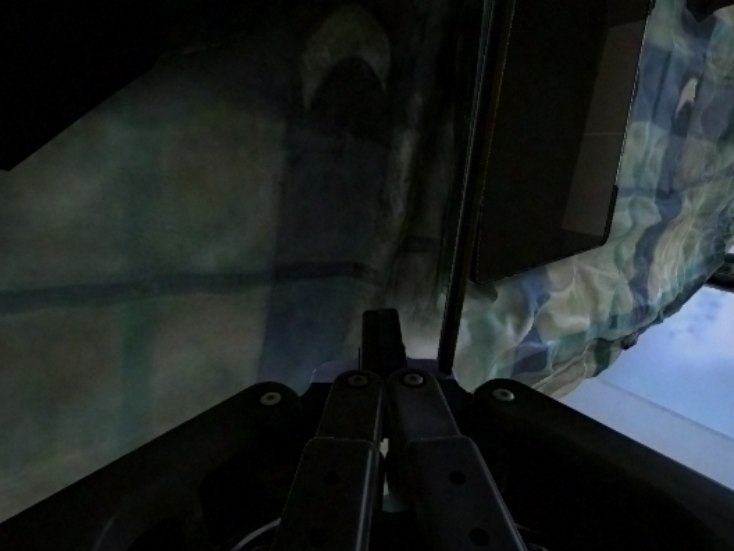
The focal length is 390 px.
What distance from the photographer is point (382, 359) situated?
0.10 m

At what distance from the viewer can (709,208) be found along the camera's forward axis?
2.166ft

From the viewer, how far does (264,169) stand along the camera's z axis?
20.2cm

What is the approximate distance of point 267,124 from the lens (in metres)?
0.20

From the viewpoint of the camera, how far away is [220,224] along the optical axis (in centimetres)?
19.3

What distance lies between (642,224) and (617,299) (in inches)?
4.06

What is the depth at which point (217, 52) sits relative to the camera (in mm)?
174

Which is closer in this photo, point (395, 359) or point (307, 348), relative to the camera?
point (395, 359)

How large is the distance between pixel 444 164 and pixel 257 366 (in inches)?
7.09

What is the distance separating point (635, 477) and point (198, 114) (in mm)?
204

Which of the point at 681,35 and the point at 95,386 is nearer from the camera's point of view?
the point at 95,386

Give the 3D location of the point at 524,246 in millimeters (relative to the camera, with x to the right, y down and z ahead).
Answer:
(146, -26, 362)

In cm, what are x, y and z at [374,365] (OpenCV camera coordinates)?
(0.2, 2.2, 9.8)

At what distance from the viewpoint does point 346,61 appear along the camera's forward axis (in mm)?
206

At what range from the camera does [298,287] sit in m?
0.22

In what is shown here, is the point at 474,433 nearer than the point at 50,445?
Yes

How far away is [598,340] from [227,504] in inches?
22.34

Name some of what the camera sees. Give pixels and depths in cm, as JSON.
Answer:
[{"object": "tablet", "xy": [573, 89], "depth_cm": 33.7}]
